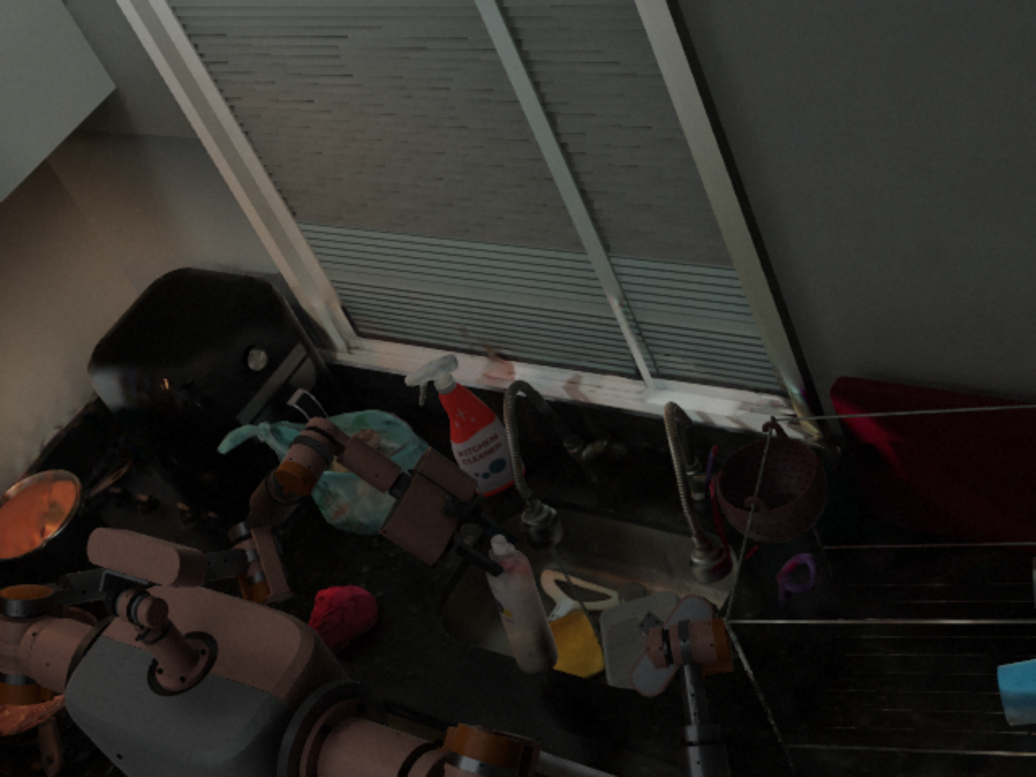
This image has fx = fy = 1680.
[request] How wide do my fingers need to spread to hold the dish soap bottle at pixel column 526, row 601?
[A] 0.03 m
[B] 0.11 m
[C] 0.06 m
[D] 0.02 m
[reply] C
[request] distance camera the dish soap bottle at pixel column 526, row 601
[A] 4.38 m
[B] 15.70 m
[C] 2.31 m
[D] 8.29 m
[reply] C
